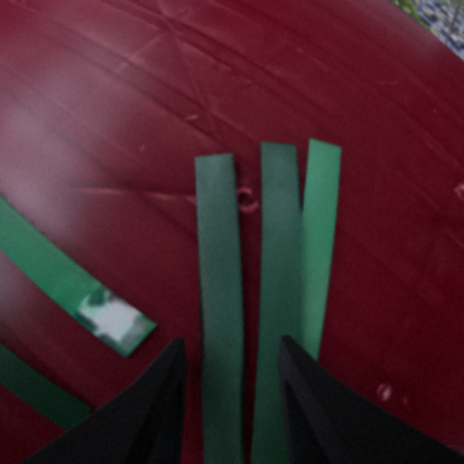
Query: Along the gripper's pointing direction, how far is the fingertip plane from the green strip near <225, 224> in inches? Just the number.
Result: 1.3
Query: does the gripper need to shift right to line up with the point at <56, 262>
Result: No
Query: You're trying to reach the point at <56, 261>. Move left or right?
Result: left
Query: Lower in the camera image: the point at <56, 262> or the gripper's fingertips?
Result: The gripper's fingertips
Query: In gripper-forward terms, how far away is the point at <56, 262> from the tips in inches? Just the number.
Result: 0.8
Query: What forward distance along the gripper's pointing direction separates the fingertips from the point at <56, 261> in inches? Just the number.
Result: 0.8
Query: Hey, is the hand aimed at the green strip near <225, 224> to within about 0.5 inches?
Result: No
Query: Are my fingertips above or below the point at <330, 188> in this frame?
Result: Below
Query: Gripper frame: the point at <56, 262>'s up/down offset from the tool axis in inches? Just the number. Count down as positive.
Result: -0.9
